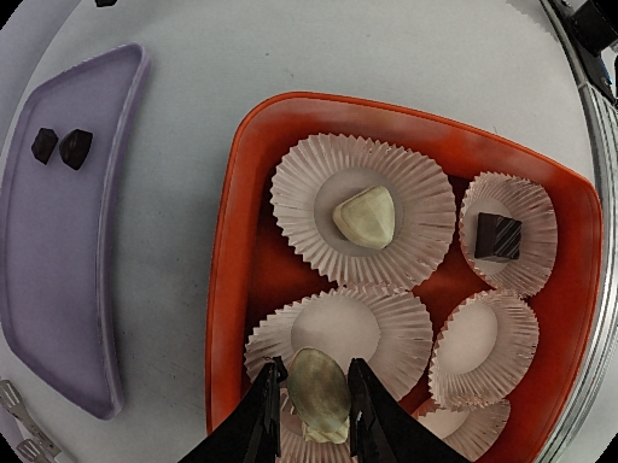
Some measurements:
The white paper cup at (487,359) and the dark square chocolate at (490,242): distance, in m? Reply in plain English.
About 0.079 m.

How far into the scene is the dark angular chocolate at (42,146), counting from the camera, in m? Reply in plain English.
The camera is 0.125 m from the dark angular chocolate at (42,146).

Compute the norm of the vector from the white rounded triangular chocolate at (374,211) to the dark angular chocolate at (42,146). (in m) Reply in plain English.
Around 0.271 m.

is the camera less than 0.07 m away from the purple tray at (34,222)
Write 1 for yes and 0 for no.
0

